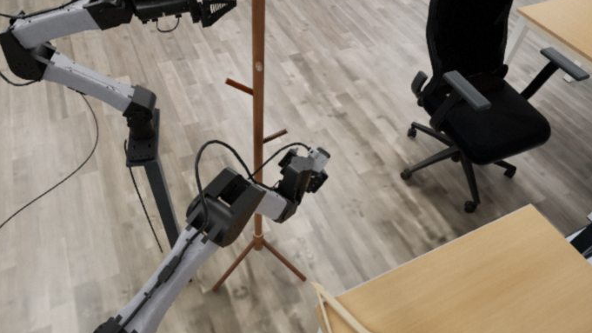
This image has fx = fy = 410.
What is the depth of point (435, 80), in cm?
205.0
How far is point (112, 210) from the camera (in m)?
2.074
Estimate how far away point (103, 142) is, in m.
2.371
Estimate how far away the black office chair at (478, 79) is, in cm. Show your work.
True span ≈ 74.3 cm
Edges: (426, 45), (550, 126)
Span in the image = √((550 − 426)² + (126 − 45)²) = 148 px
Depth = focal length × true span / span in the image = 410 × 74.3 / 148 = 205.8 cm
